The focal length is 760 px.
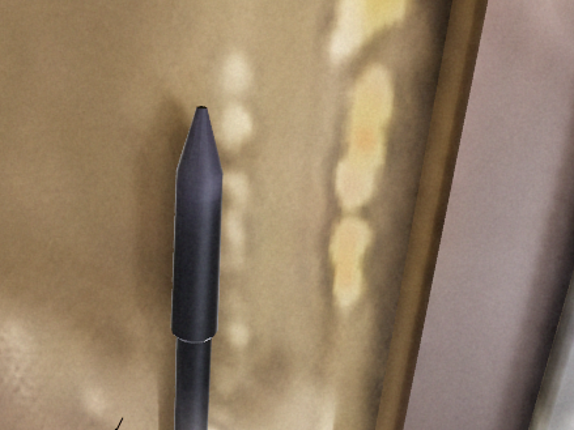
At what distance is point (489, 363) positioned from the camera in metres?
0.153

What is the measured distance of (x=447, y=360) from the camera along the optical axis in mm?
152

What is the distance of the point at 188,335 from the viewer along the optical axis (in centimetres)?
15.3

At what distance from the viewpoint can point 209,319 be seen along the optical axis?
15.3 cm

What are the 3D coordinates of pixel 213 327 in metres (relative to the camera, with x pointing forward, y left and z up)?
(0.155, 0.015, -0.023)

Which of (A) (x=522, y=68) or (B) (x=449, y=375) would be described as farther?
(B) (x=449, y=375)

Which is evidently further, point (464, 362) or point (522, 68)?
point (464, 362)

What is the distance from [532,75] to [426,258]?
0.124ft

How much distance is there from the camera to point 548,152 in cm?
13.6

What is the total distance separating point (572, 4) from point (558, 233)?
4.1 cm

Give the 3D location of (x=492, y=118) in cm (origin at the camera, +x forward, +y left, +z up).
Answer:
(13.3, -3.5, 1.7)

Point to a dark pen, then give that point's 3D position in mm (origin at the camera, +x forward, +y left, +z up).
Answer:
(194, 320), at (151, 19, -21)

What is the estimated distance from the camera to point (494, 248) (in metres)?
0.143

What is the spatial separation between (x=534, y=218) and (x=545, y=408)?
0.127ft

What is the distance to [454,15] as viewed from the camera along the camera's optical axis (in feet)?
0.452

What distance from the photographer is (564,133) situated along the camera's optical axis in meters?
0.135
